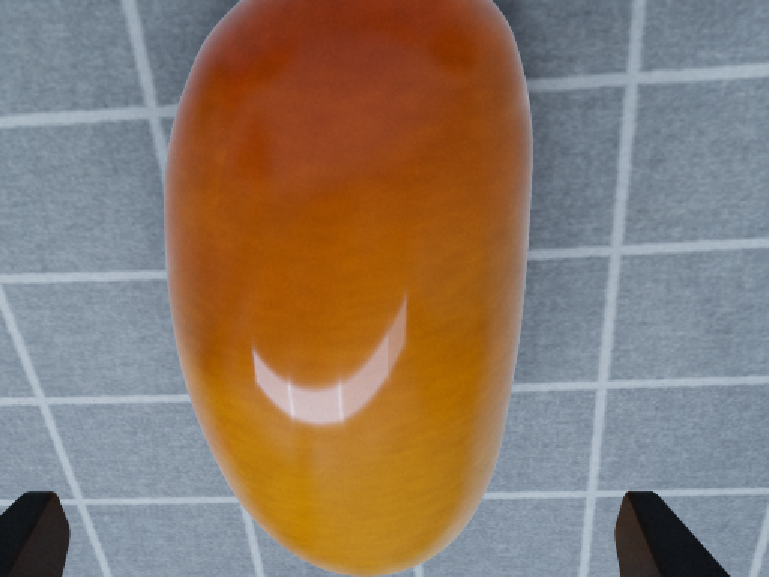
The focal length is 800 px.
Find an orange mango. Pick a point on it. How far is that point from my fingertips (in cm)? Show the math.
Where the fingertips would meet: pixel (341, 512), depth: about 11.5 cm
Orange mango: pixel (386, 349), depth: about 11.4 cm
Ahead = object depth - fingertip depth = 11.4 - 11.5 = -0.1 cm
Right of the fingertips: about 0.7 cm
Down from the fingertips: about -2.4 cm
Straight-line distance = sqrt(ahead^2 + right^2 + down^2) = sqrt((-0.1)^2 + 0.7^2 + (-2.4)^2) = 2.5 cm
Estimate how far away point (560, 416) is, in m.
0.199
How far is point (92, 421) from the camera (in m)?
0.210
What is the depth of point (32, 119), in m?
0.164
